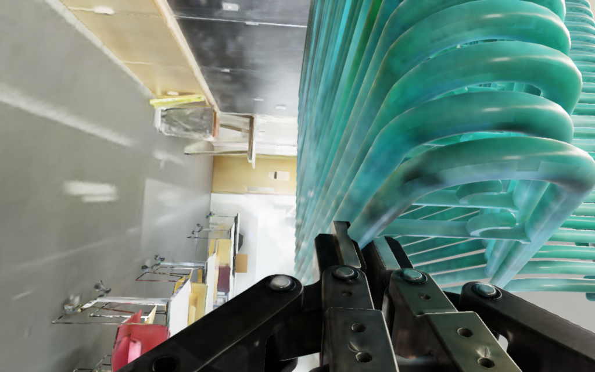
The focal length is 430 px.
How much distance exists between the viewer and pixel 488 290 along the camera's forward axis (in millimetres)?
115

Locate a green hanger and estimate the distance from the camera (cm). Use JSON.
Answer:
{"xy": [479, 156], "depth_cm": 8.3}

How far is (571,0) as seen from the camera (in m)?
0.341

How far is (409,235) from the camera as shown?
0.139 meters

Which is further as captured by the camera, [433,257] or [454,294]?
[433,257]

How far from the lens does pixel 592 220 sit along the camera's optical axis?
0.275 m

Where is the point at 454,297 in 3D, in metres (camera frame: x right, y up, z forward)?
(0.044, -0.031, 0.122)

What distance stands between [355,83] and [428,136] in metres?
0.064

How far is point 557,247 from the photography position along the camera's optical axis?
26.6 cm

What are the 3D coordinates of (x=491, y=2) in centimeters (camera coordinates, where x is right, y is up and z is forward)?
(4.2, 4.0, 9.4)

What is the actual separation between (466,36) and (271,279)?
7.5 cm

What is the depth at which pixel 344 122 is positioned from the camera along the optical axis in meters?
0.175

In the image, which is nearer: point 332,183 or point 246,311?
point 246,311

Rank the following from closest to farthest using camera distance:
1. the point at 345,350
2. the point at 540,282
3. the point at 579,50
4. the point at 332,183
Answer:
the point at 345,350 → the point at 332,183 → the point at 540,282 → the point at 579,50

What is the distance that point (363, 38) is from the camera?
14.2cm

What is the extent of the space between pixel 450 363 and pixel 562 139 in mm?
54

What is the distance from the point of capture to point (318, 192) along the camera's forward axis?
0.841ft

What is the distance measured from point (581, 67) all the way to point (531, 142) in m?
0.297
